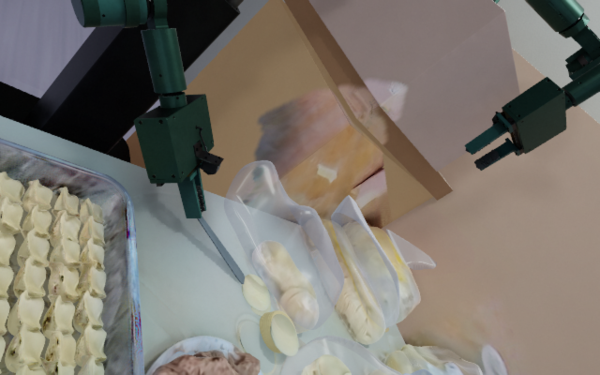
Q: Which is at less depth: the raw dumpling seen at column 84, row 344 or the clear bag seen at column 264, row 236?
[A] the clear bag
[B] the raw dumpling
A: [B]
Q: Depth ordering question: the spot at pixel column 96, row 135 in front of the dumpling rows seen at column 22, row 322 relative to the camera?
[A] No
[B] Yes
A: [A]
Q: What is the distance between the camera and the grey filling spatula seen at column 212, row 234?
[A] 130.1 centimetres
[B] 60.4 centimetres
A: [B]
Q: which one closer to camera, the spot at pixel column 381, row 330 or the spot at pixel column 265, row 307?
[A] the spot at pixel column 265, row 307
[B] the spot at pixel column 381, row 330
A: [A]
Q: When you look at this photo, can you tell me which of the two, the spot at pixel column 164, row 138 or the spot at pixel column 576, row 68, is positioned farther away from the camera that took it?
[A] the spot at pixel column 576, row 68
[B] the spot at pixel column 164, row 138
A: [A]
Q: Range to the spot at pixel column 148, row 81?
[A] 292.8 centimetres
[B] 37.0 centimetres
[C] 146.9 centimetres
[D] 73.7 centimetres
A: [D]
